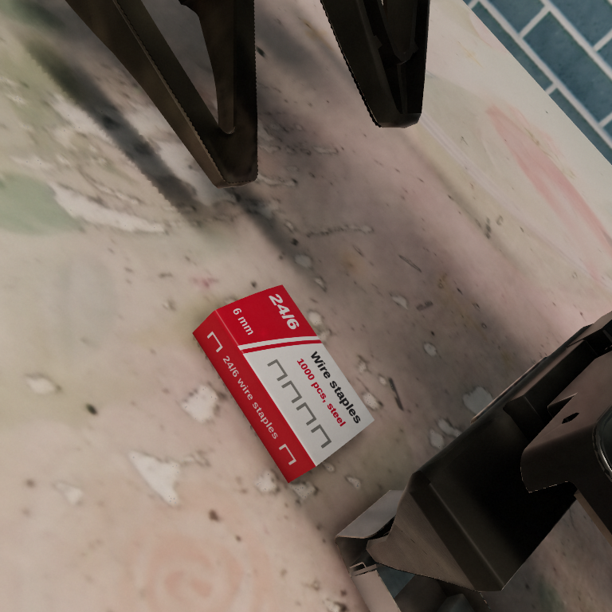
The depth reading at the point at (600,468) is 6.5 cm.
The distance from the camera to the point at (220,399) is 16.4 cm.
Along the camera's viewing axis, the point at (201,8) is 17.9 cm out.
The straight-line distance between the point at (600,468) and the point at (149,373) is 11.7 cm.
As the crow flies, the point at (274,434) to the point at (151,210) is 8.2 cm.
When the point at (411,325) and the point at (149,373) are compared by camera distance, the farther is the point at (411,325).
